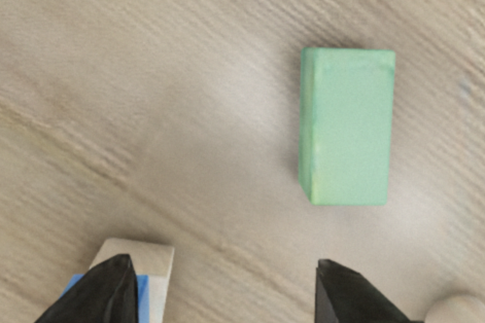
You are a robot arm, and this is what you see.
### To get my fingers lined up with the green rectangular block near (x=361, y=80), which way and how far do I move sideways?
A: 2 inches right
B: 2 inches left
A

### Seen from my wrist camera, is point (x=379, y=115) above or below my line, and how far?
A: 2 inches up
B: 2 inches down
A

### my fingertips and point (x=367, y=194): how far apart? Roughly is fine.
3 inches

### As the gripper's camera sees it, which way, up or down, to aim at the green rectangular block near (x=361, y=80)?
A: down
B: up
B

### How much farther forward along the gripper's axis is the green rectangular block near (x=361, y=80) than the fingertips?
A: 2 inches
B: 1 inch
A

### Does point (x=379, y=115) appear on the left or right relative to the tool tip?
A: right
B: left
A

